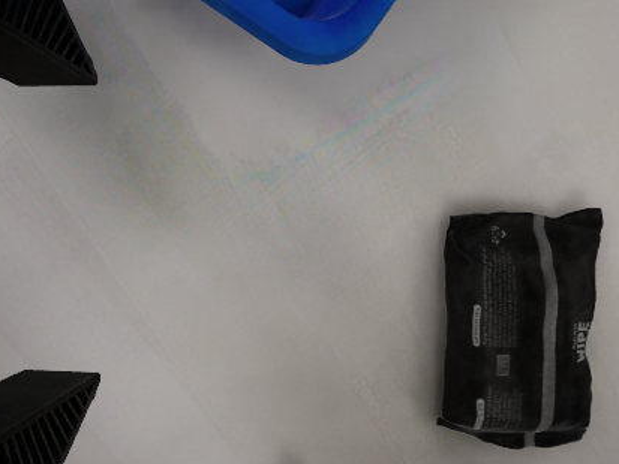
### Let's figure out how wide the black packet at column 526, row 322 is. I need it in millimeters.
Approx. 76 mm.

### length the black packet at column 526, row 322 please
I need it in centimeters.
Approx. 13.9 cm.

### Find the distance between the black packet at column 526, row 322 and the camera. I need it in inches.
Approx. 11.3 in.

